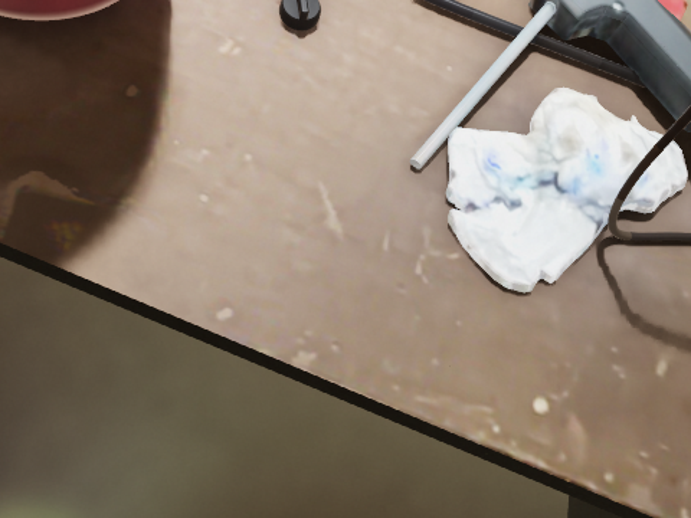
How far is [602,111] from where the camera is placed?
371 mm

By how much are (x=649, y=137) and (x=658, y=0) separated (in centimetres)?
8.0

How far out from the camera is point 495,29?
1.250 ft

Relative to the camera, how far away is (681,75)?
365 mm

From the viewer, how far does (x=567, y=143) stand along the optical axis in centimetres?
35.0

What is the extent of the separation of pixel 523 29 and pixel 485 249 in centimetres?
12.3

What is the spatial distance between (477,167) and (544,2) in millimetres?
108

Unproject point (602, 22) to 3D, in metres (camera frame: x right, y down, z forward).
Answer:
(0.133, -0.122, 0.379)

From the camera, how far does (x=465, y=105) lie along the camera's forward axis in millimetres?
354

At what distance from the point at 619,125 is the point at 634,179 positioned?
0.059 metres

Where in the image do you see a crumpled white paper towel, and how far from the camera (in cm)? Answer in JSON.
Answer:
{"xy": [560, 197], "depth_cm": 34.7}

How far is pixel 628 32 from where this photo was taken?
0.375 m

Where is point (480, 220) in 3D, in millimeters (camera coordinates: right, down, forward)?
(62, -17, 338)

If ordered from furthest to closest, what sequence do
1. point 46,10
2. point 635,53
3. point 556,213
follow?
point 635,53
point 556,213
point 46,10

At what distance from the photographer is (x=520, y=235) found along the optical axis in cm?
34.0

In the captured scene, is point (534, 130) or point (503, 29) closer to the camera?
point (534, 130)

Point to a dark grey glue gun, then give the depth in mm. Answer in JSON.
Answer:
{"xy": [657, 43], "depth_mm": 368}

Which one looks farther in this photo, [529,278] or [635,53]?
[635,53]

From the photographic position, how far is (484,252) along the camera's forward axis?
0.334m

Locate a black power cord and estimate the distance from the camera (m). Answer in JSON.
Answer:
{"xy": [554, 45], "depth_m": 0.380}
